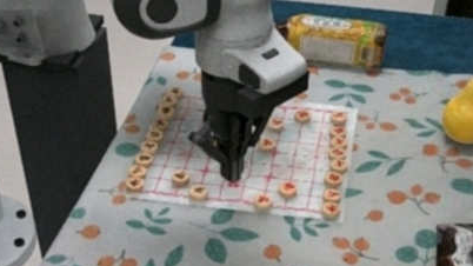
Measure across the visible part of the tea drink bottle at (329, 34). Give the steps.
Real size ≈ 7.1 cm
Endpoints: (326, 62), (331, 17)
Size in the image = √((331 − 326)² + (62 − 17)²) = 45 px
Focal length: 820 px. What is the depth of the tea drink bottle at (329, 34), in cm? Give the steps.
Depth = focal length × real size / size in the image = 820 × 7.1 / 45 = 129.4 cm
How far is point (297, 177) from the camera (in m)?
1.129
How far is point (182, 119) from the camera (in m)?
1.236
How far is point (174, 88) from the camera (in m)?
1.280
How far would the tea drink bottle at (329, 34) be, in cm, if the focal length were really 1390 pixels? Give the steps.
Depth = focal length × real size / size in the image = 1390 × 7.1 / 45 = 219.3 cm
